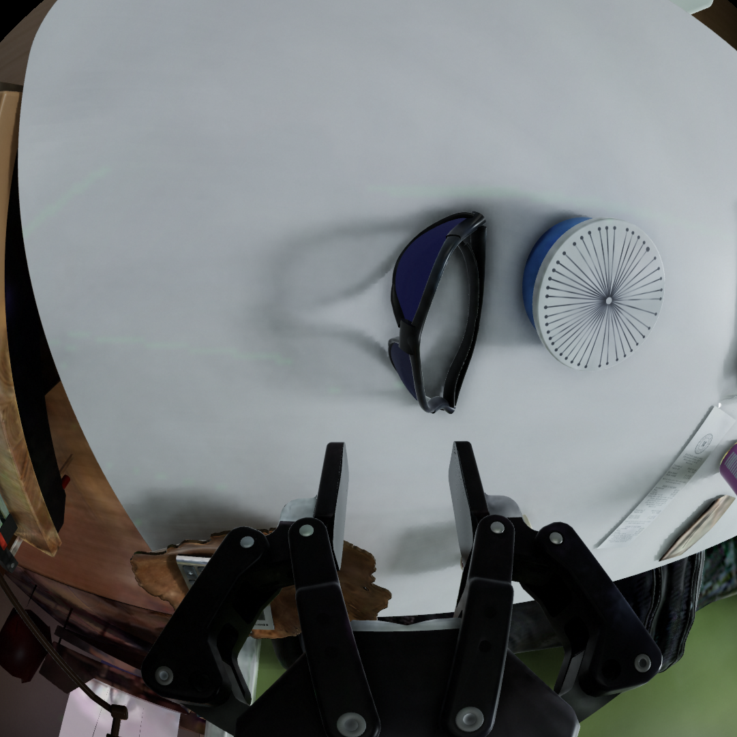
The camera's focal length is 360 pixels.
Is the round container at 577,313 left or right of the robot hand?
right

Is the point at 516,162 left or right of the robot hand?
right

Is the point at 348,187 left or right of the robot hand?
left

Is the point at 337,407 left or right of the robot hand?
left

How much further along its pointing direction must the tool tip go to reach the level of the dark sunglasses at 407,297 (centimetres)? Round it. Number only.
8

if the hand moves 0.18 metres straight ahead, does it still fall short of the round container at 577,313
No.

